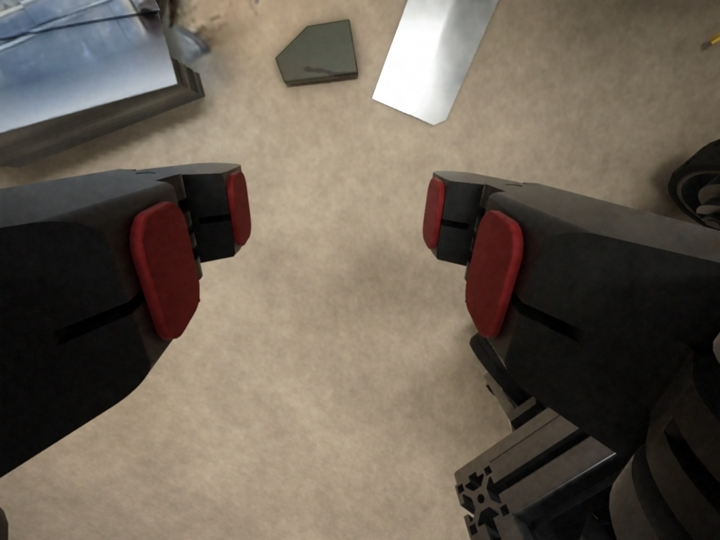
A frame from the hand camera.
How long would a straight line from the large metal panel at (51, 89) to the thin flat plate at (427, 53) be? In cm, please.
around 40.3 cm
Looking at this picture, how long is the olive-green five-sided block? In cm, please.
around 9.5 cm
